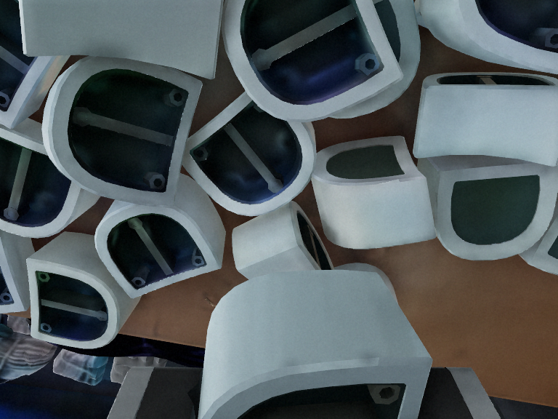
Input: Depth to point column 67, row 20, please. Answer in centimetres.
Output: About 9.5 cm
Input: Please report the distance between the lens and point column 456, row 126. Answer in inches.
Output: About 5.5 in
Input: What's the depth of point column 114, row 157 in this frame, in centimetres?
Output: About 14.0 cm
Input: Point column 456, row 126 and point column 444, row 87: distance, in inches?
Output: About 0.6 in
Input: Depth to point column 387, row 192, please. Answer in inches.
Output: About 5.4 in
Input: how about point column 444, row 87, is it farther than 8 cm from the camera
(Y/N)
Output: Y
